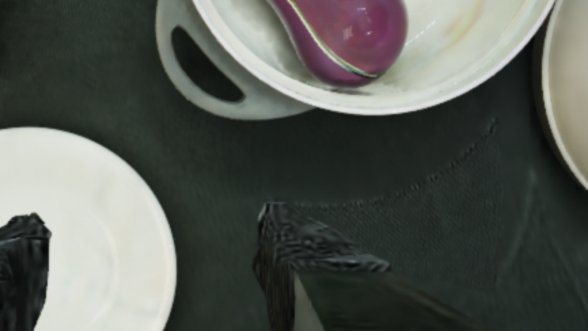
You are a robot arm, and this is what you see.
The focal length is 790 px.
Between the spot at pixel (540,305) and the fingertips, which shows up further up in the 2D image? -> In the 2D image, the fingertips appear further up.
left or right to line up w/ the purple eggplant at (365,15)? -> Right, I think.
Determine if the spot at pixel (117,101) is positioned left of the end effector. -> Yes.
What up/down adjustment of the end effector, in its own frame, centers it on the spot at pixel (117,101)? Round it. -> The gripper should go 6cm down.
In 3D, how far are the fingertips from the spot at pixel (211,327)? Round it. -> The spot at pixel (211,327) is 18cm away.
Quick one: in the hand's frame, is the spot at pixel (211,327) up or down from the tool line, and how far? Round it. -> Move 13cm down.
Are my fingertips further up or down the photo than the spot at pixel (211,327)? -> The fingertips are further up in the photo.
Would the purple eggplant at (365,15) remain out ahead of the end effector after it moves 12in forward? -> No.
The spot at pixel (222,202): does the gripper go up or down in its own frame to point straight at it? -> Move the gripper down.
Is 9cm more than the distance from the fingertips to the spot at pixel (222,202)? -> No.
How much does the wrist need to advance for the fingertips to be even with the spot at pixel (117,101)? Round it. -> Close to 15cm.
